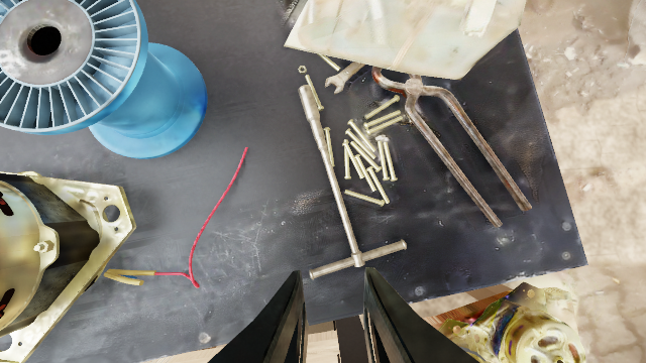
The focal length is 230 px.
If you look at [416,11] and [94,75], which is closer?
[94,75]

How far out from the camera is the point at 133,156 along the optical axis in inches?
9.17

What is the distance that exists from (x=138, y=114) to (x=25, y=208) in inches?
4.02

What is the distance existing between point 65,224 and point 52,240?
2.5 centimetres

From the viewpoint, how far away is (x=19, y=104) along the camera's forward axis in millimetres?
150

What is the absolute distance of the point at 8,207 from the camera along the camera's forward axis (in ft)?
0.53

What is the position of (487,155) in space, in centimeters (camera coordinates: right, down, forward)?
(16.9, -2.7, 23.8)

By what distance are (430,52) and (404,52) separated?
2.2 cm

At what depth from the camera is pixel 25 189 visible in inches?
7.60

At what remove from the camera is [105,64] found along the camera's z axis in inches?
6.20

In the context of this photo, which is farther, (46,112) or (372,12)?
(372,12)

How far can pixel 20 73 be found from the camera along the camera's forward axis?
0.15 meters

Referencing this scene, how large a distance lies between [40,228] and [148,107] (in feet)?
0.39

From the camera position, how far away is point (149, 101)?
0.653ft

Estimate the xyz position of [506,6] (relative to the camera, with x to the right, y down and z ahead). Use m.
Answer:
(0.132, -0.126, 0.166)

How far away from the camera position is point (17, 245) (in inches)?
6.21

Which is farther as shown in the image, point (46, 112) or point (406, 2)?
point (406, 2)
